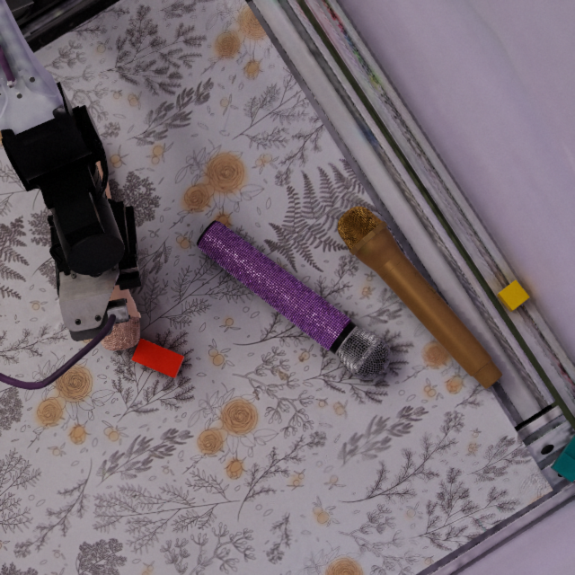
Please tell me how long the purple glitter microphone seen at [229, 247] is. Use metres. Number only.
0.24
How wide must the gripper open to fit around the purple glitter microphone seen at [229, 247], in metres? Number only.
0.04
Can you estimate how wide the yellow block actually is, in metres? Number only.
0.03
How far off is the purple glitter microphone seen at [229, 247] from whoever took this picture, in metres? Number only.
1.88
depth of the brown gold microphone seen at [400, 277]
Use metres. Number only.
1.87
